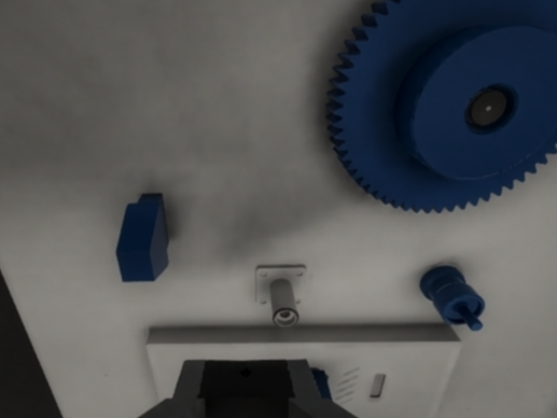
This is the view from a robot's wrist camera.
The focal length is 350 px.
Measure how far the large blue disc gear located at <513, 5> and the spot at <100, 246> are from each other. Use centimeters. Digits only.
12.8

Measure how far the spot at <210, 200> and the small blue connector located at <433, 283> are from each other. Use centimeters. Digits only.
8.1

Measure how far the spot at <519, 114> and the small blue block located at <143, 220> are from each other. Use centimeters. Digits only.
9.3

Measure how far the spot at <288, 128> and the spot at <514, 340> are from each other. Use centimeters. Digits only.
12.5

